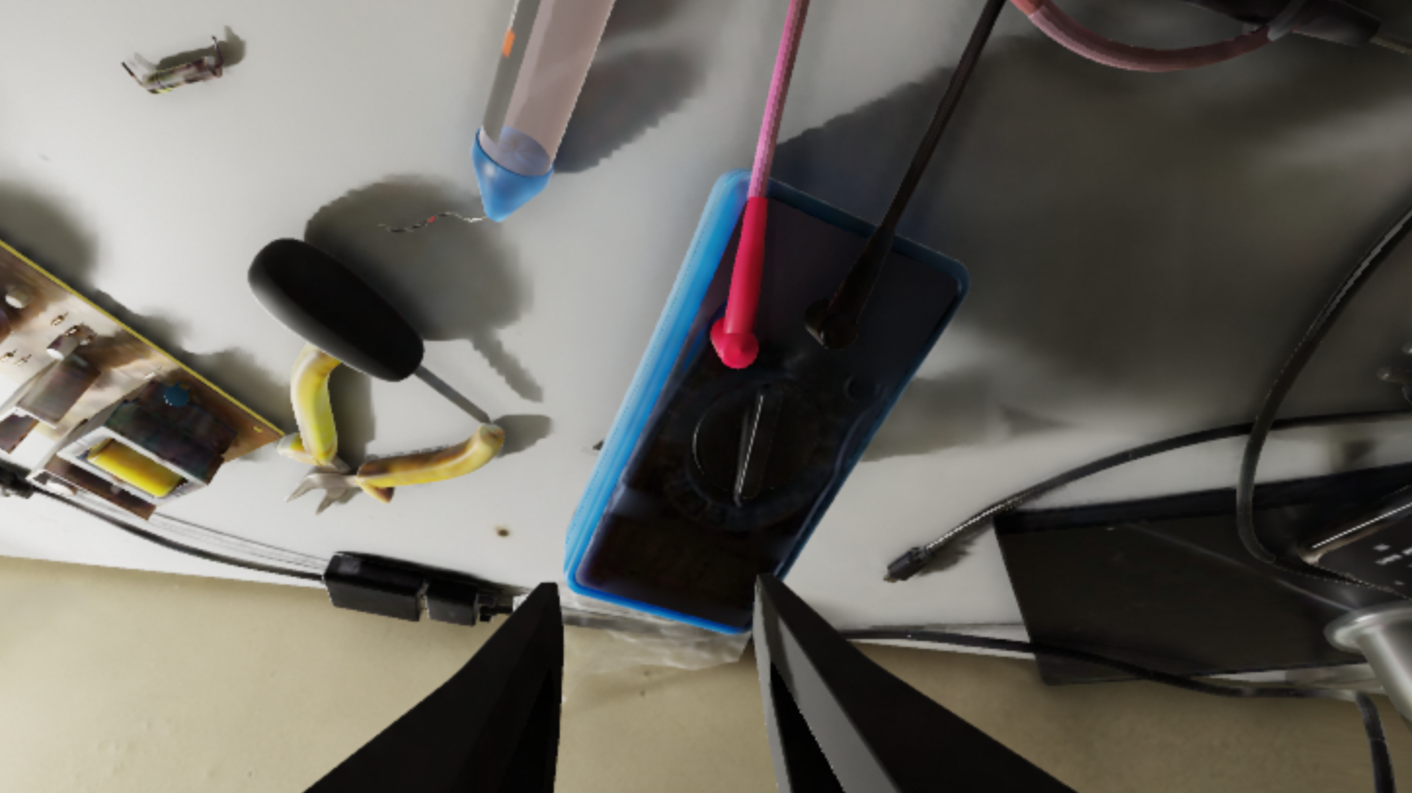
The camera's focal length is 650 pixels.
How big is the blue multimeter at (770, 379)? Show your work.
Physical span ≈ 12.3 cm
Edge pixels: (653, 614), (853, 214)
Apparent span = √((853 - 653)² + (614 - 214)²) = 447 px
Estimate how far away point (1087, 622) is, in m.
0.314
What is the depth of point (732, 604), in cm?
20.1
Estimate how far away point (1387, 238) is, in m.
0.158
